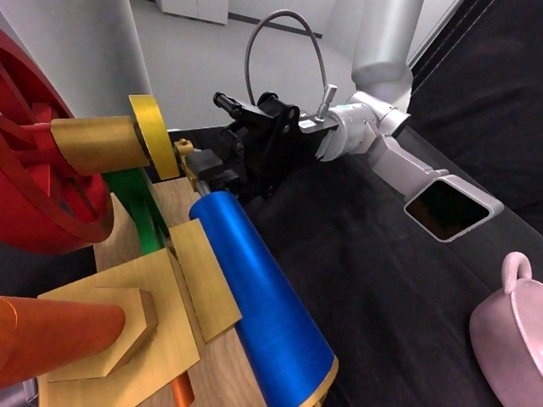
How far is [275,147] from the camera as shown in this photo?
12.6 cm

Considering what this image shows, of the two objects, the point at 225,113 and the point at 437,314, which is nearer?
the point at 437,314

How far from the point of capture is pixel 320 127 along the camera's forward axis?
0.157 m

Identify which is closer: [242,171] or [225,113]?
[242,171]

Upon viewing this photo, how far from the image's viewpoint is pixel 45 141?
75 mm

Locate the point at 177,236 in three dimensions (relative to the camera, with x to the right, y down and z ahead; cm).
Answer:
(-4.2, 1.5, 7.5)

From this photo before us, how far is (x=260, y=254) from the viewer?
0.073 meters

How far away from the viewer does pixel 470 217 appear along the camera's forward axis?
0.399ft

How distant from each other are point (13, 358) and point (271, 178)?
5.65 inches

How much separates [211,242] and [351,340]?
0.608 ft

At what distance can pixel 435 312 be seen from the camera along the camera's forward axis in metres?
0.211

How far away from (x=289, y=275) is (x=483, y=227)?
44.1cm

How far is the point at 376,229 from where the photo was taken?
0.257m

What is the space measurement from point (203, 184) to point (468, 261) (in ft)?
1.375

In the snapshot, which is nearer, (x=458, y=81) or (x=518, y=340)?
(x=518, y=340)

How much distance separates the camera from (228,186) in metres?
0.130

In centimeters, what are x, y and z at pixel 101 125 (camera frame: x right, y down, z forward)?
(-8.4, -3.8, 8.3)

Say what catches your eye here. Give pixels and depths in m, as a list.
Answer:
- cylinder [249, 300]: 0.061 m
- yellow disc [156, 147]: 0.088 m
- piston [198, 185]: 0.105 m
- pipe [60, 354]: 0.020 m
